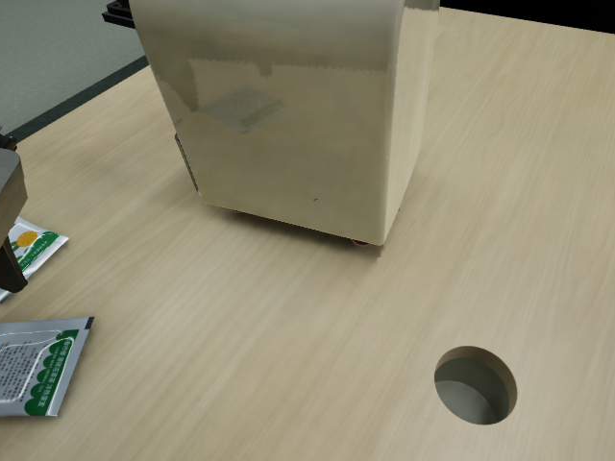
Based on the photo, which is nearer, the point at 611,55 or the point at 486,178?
the point at 486,178

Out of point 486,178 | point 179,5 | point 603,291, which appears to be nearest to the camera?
point 179,5

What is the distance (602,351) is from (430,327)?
0.109m

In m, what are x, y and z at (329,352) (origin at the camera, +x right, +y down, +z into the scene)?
(0.015, 0.082, 0.280)

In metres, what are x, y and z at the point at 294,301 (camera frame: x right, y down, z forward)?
(-0.009, 0.052, 0.310)

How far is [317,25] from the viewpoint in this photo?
206 mm

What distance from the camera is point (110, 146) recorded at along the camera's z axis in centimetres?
46.1

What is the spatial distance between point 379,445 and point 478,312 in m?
0.114

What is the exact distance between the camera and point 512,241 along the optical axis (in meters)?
0.327

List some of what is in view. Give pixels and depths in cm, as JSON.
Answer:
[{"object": "sachet", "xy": [16, 365], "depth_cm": 28.6}]

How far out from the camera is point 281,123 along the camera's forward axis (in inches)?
10.21

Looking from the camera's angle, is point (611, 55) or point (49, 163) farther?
point (611, 55)

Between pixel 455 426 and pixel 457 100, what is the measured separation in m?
0.355

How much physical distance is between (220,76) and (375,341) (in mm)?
195

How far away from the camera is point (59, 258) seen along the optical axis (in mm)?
359

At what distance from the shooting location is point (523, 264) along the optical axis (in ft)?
1.023

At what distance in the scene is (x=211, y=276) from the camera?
0.332 m

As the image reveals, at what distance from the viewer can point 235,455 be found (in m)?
0.244
